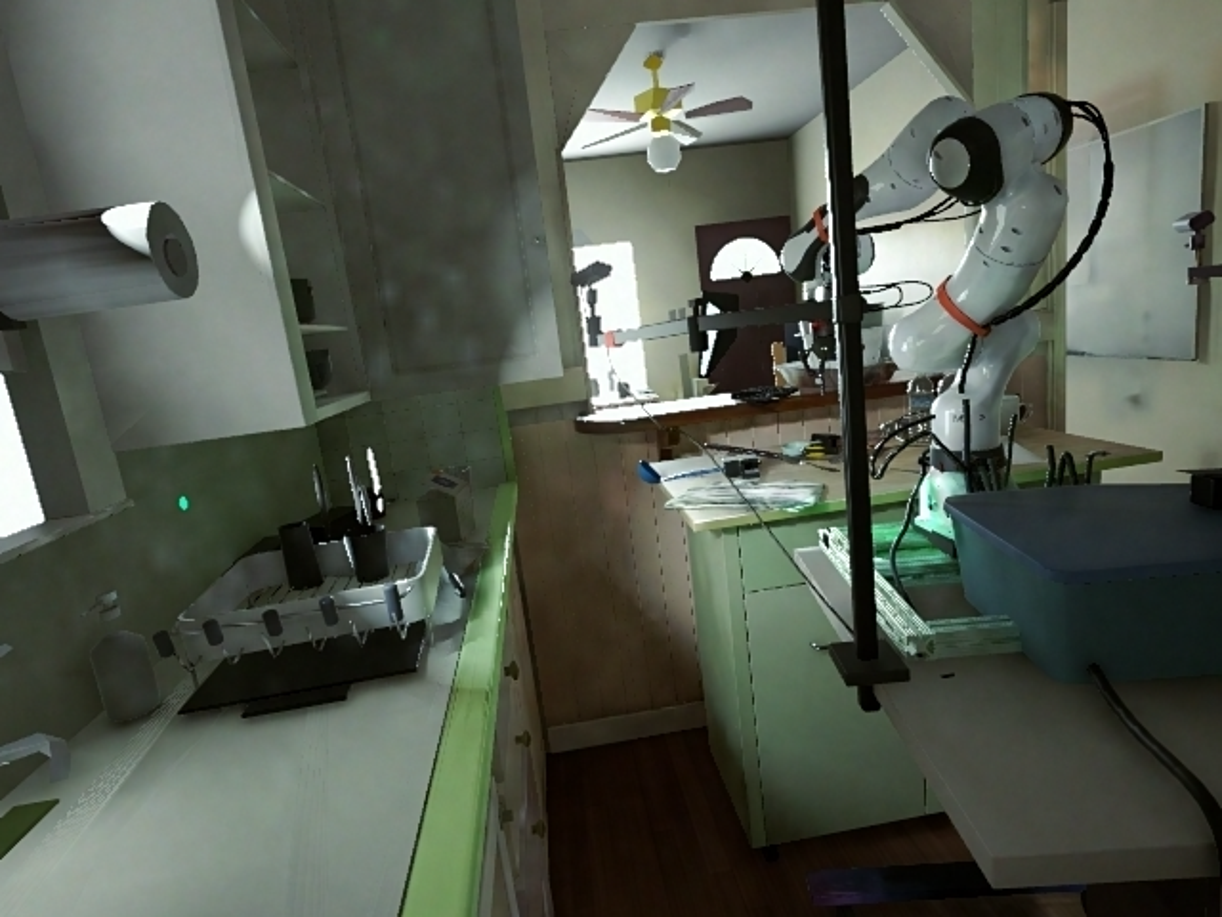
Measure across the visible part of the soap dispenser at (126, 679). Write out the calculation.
Actual size ≈ 11.7 cm
Edges: (113, 632), (137, 717)
Apparent size = √((137 - 113)² + (717 - 632)²) = 88 px
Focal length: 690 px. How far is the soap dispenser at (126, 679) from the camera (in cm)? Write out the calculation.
Depth = focal length · actual size / apparent size = 690 · 11.7 / 88 = 91.7 cm
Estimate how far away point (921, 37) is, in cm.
198.4
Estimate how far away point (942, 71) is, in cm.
201.0
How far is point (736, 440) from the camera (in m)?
2.148
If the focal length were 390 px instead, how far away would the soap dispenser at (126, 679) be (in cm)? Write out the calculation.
Depth = focal length · actual size / apparent size = 390 · 11.7 / 88 = 51.9 cm
